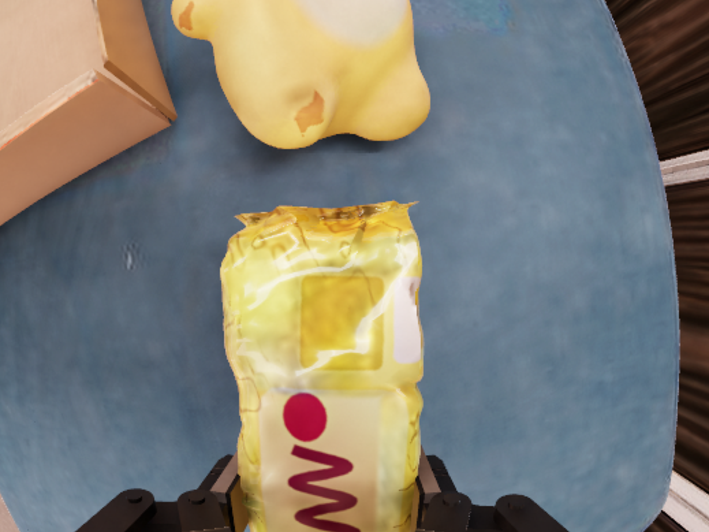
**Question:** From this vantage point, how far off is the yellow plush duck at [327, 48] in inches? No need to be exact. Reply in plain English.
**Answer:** Close to 7 inches.

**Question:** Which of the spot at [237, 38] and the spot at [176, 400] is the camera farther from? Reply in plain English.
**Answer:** The spot at [176, 400] is more distant.

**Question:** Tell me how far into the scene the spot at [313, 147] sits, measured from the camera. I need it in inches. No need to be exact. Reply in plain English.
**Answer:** The depth is 10 inches.

